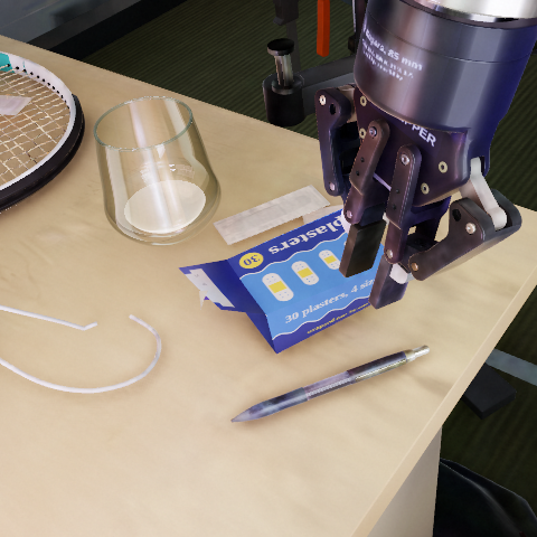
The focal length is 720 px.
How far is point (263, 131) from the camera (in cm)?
71.5
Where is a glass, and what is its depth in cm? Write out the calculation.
Pixel: (149, 186)
Edge pixels: (147, 96), (169, 246)
Span in the image = sqrt((169 - 147)**2 + (246 - 96)**2) = 152 px
Actual span ~ 12.1 cm
Distance = focal length * actual span / span in the image = 720 * 12.1 / 152 = 57.3 cm
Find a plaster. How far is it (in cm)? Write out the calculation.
Pixel: (257, 218)
Edge pixels: (220, 234), (321, 194)
Span in the image = sqrt((321 - 220)**2 + (234 - 194)**2) = 109 px
Actual span ~ 9.5 cm
Distance = focal length * actual span / span in the image = 720 * 9.5 / 109 = 62.8 cm
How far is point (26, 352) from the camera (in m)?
0.524
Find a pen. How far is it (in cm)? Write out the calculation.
Pixel: (303, 396)
Edge pixels: (230, 421), (429, 348)
Span in the image = sqrt((429 - 230)**2 + (421 - 348)**2) = 212 px
Actual span ~ 14.1 cm
Distance = focal length * actual span / span in the image = 720 * 14.1 / 212 = 47.9 cm
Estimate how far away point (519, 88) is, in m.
2.190
